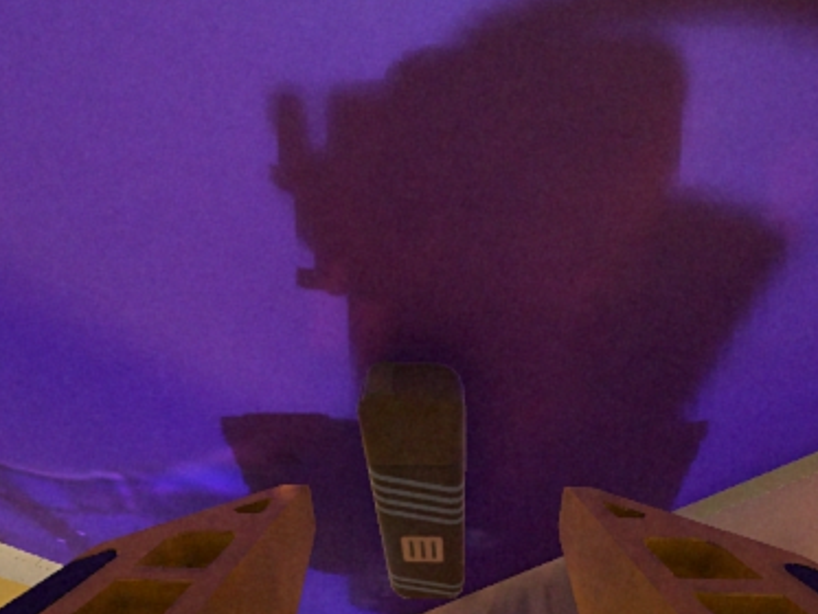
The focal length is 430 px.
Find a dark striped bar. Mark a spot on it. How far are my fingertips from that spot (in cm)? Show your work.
Where the fingertips would meet: at (435, 509), depth ≈ 9.2 cm
Dark striped bar: at (404, 406), depth ≈ 7.9 cm
Forward = object depth - fingertip depth = 7.9 - 9.2 = -1.3 cm
Right of the fingertips ≈ -0.6 cm
Down from the fingertips ≈ -2.4 cm
Straight-line distance = √(forward² + right² + down²) = √((-1.3)² + (-0.6)² + (-2.4)²) = 2.8 cm
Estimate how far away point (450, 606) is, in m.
0.149
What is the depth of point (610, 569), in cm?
6.7
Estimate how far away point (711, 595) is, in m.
0.053
